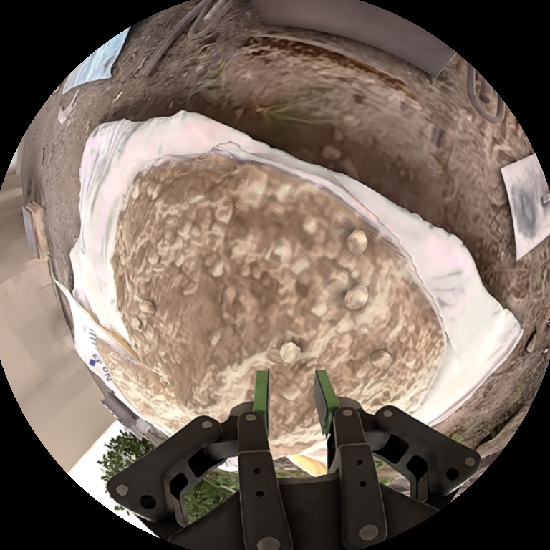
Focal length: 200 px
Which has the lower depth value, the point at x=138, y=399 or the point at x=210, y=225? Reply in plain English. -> The point at x=210, y=225 is closer.
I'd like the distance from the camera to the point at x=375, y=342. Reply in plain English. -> Roughly 15.1 cm from the viewpoint.
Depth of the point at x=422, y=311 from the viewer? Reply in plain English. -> Around 14.8 cm.
